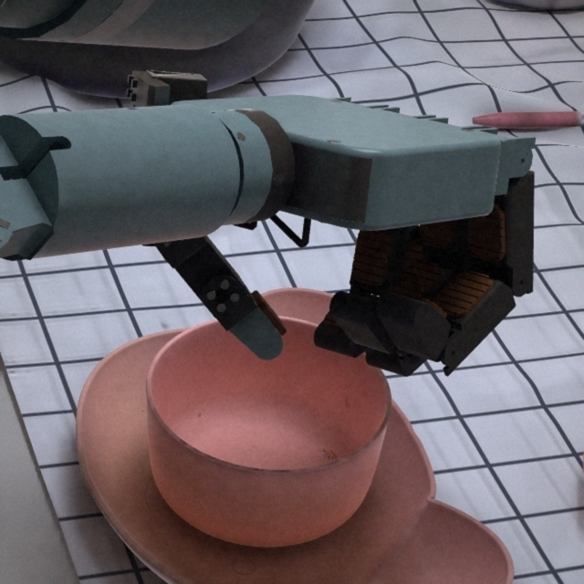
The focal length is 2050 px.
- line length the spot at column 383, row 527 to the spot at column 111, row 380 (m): 0.15
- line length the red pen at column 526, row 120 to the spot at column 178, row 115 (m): 0.56
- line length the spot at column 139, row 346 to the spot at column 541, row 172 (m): 0.32
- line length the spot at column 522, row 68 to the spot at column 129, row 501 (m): 0.51
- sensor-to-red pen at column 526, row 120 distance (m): 1.24
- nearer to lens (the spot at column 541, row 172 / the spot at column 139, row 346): spot at column 139, row 346
